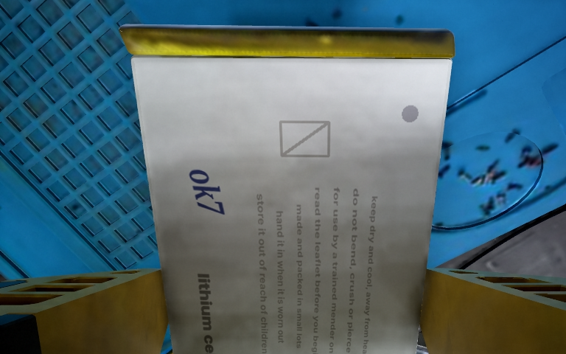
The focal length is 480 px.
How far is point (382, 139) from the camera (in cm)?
10.1
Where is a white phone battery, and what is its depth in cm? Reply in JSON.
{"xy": [253, 144], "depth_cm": 10.2}
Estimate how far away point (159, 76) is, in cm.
9.6
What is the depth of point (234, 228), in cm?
11.2
